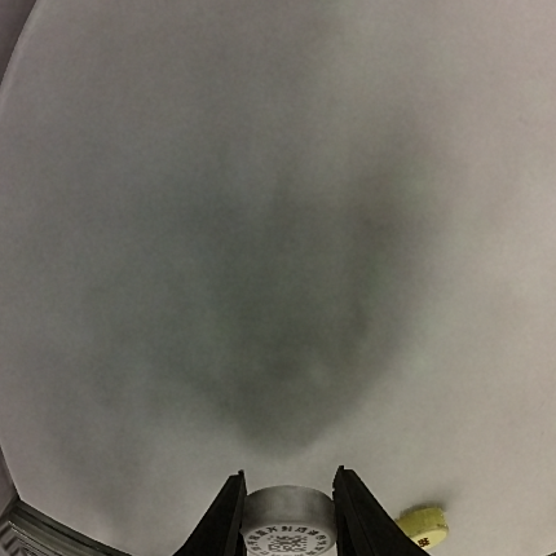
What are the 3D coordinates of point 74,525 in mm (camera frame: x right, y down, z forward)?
(-144, 172, 141)

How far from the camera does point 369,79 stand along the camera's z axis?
0.070 meters

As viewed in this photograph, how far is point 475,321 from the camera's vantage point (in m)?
0.089

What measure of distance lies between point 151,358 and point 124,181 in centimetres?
5.5

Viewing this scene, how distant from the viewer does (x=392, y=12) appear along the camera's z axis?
0.207ft

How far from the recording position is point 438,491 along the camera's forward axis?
0.117 meters

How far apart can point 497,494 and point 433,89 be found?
0.203 m

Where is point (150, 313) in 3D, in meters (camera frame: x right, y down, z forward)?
(-0.038, 0.011, 0.090)

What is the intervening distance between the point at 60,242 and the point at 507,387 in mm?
170

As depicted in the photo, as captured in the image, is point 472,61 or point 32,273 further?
point 32,273

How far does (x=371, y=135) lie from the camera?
75mm

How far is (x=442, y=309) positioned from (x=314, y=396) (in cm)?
4.9

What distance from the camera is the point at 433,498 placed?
0.388ft

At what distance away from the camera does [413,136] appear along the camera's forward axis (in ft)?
0.243

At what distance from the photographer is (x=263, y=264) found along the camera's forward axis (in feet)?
0.280

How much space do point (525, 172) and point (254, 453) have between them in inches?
5.34

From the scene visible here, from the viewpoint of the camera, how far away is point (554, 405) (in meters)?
0.102

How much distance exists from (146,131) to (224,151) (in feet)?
0.076

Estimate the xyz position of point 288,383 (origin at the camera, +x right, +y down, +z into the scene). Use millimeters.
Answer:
(3, 33, 96)
